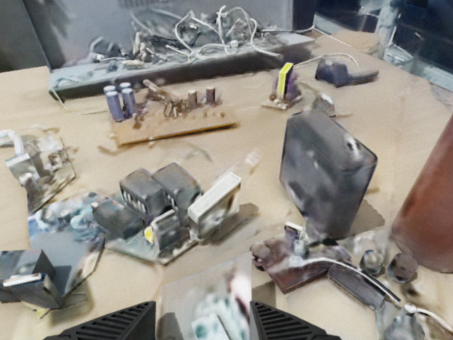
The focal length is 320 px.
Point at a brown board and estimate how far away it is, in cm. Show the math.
Pixel: (186, 115)
Edge pixels: (111, 116), (214, 96)
Size in the image = √((214 - 111)² + (116 - 96)²) = 105 px
Real size ≈ 13.2 cm
Distance from the camera = focal length · real size / size in the image = 320 · 13.2 / 105 = 40.2 cm
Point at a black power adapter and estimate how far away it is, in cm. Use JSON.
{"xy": [330, 163], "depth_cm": 21.8}
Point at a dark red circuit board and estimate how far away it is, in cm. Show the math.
Pixel: (284, 256)
Edge pixels: (250, 247), (377, 272)
Size in the image = √((377 - 250)² + (272 - 247)²) = 129 px
Real size ≈ 9.3 cm
Distance from the camera = focal length · real size / size in the image = 320 · 9.3 / 129 = 23.1 cm
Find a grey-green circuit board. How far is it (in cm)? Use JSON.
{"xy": [408, 336], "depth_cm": 18.3}
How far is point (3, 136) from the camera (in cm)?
33.6
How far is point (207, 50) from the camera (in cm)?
51.7
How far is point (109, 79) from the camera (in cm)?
43.6
